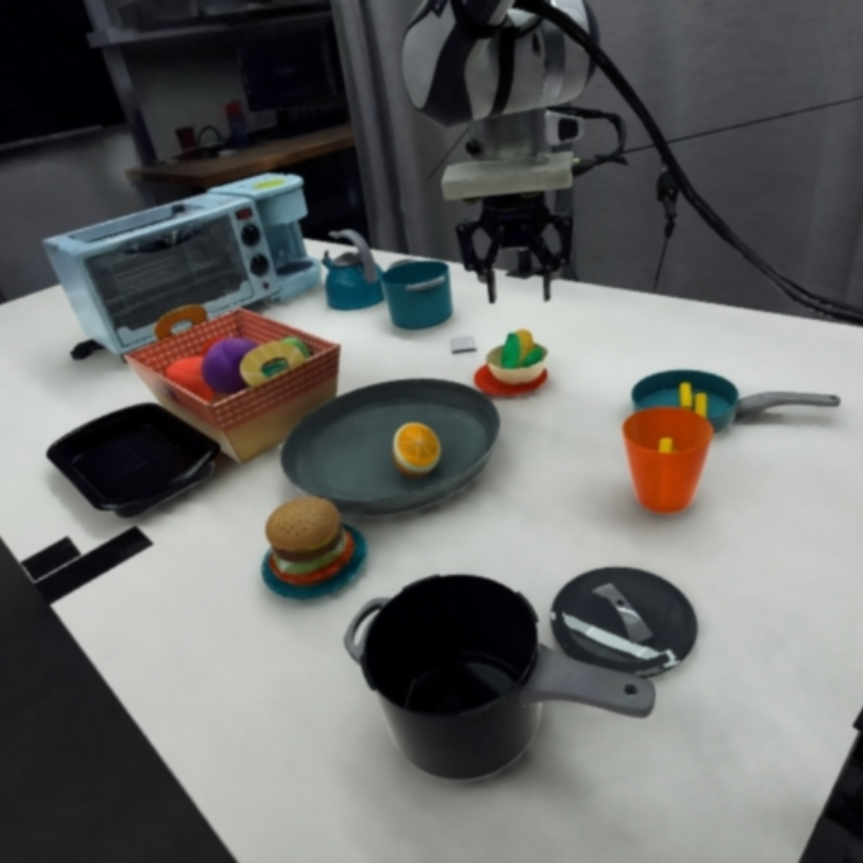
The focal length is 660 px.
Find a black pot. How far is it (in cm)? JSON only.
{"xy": [422, 641], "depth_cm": 49.5}
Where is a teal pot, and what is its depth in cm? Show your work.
Pixel: (407, 281)
Opposite edges: (385, 299), (450, 286)
Size in the image = √((450 - 385)² + (299 - 286)²) = 66 px
Real size ≈ 10.7 cm
Distance = focal length × real size / size in the image = 660 × 10.7 / 66 = 107.0 cm
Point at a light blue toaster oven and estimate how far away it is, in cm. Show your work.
Pixel: (213, 266)
Opposite edges: (70, 305), (301, 235)
Size in the image = √((301 - 70)² + (305 - 235)²) = 241 px
Real size ≈ 45.8 cm
Distance = focal length × real size / size in the image = 660 × 45.8 / 241 = 125.4 cm
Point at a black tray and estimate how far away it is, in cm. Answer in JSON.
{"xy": [155, 457], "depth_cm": 83.9}
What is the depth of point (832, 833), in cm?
105.2
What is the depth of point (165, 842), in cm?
118.7
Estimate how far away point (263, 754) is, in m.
0.47
